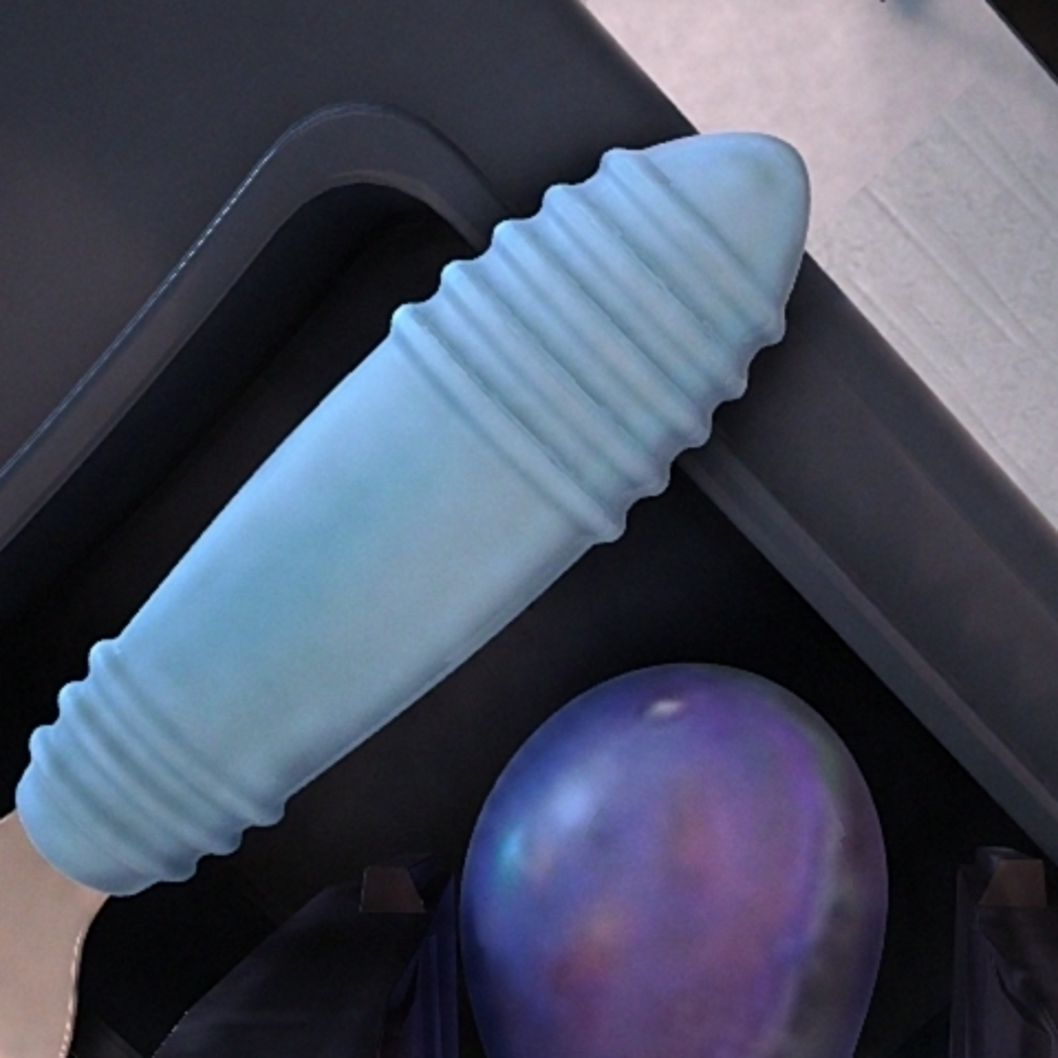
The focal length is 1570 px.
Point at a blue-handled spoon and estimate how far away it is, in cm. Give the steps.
Location: (644, 289)
Opposite edges: (229, 503), (421, 696)
Apparent size = √((421 - 229)² + (696 - 503)²) = 272 px
Real size ≈ 2.1 cm
Depth = focal length × real size / apparent size = 1570 × 2.1 / 272 = 12.1 cm
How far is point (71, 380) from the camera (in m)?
0.134
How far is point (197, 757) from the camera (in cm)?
12.3
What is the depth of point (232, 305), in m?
0.136
